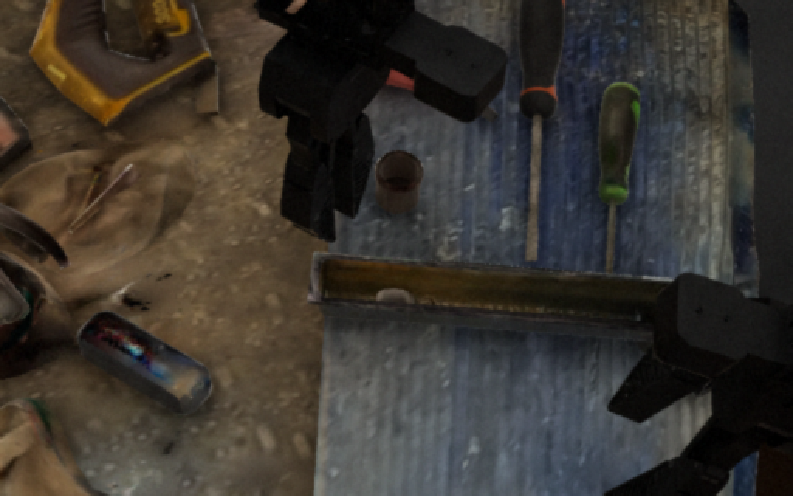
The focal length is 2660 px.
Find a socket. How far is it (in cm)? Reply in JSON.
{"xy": [395, 199], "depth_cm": 195.1}
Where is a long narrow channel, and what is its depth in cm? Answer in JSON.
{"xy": [443, 306], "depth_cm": 188.9}
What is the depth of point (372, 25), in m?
1.688
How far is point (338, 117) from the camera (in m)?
1.753
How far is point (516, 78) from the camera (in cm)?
204.5
